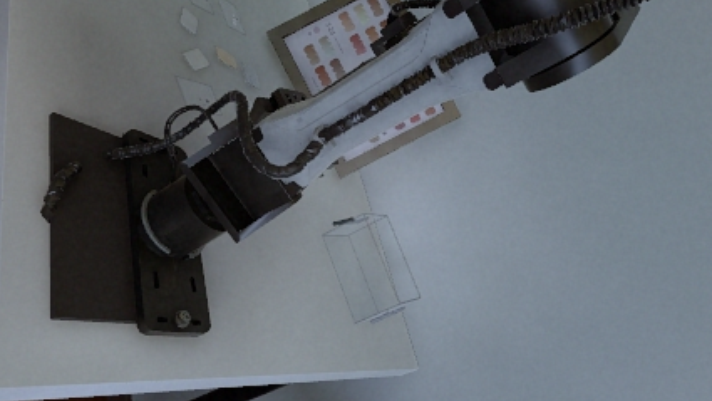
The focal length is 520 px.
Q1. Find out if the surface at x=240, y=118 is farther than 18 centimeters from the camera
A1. Yes

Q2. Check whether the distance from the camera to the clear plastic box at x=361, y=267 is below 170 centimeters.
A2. Yes

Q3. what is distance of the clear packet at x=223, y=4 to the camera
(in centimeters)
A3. 80.1 centimeters

